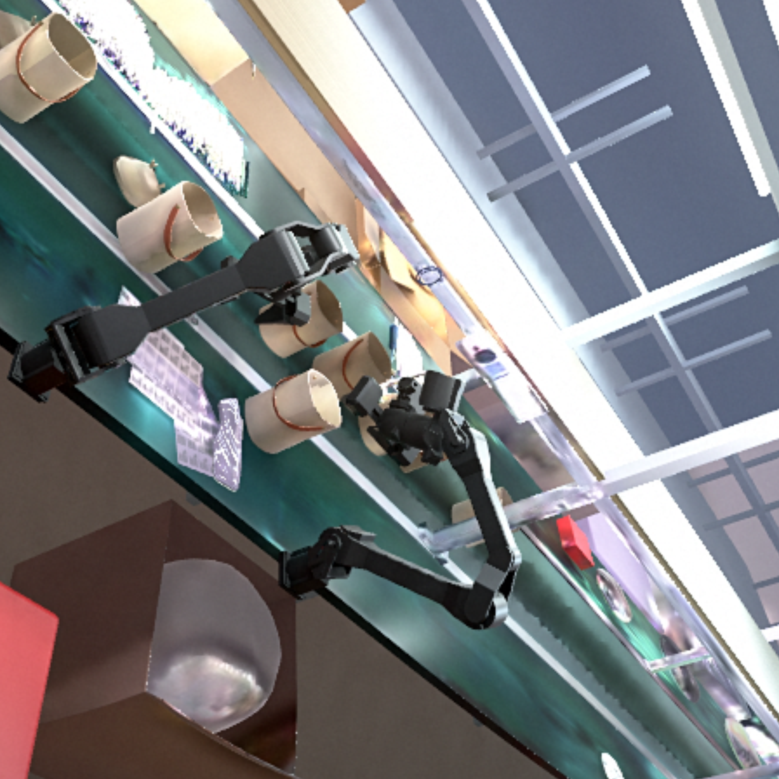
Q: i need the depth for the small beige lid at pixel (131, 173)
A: 1.67 m
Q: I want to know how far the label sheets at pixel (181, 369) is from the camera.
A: 1.57 m
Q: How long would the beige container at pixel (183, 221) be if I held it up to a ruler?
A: 0.18 m
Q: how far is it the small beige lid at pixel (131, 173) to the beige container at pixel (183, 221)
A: 0.20 m
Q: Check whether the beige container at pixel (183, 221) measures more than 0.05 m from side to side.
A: yes
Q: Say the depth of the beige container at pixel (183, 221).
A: 1.53 m
